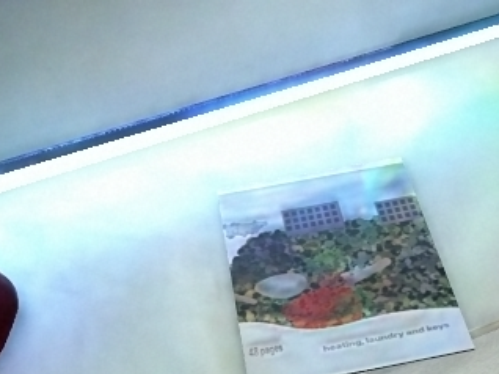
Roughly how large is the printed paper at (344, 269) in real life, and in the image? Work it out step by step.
Real size: about 21.8 cm
Edge pixels: (233, 292), (437, 251)
Size in the image = sqrt((437 - 233)^2 + (292 - 251)^2) = 208 px
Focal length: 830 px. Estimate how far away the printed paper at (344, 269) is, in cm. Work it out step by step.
Depth = focal length * real size / size in the image = 830 * 21.8 / 208 = 87.0 cm
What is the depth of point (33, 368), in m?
0.82
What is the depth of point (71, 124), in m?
0.95
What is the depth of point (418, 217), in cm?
91.6
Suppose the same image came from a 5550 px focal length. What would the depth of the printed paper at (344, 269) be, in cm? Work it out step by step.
Depth = focal length * real size / size in the image = 5550 * 21.8 / 208 = 581.7 cm
